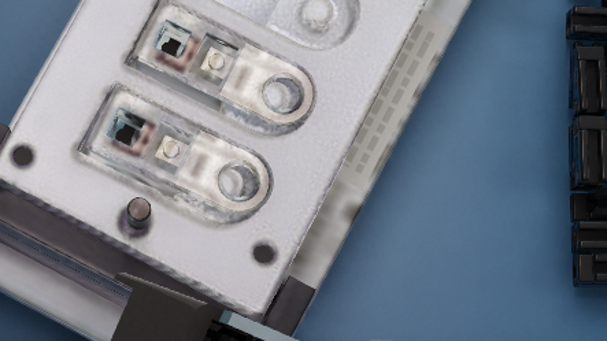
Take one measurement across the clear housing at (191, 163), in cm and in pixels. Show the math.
Actual span ≈ 4.6 cm
Edge pixels: (98, 118), (267, 200)
Span in the image = √((267 − 98)² + (200 − 118)²) = 188 px
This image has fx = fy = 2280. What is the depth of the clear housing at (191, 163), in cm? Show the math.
Depth = focal length × actual span ÷ span in the image = 2280 × 4.6 ÷ 188 = 55.8 cm
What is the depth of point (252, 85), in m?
0.57
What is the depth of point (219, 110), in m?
0.58
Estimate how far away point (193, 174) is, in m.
0.56
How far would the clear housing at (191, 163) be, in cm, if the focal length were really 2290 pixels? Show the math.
Depth = focal length × actual span ÷ span in the image = 2290 × 4.6 ÷ 188 = 56.0 cm
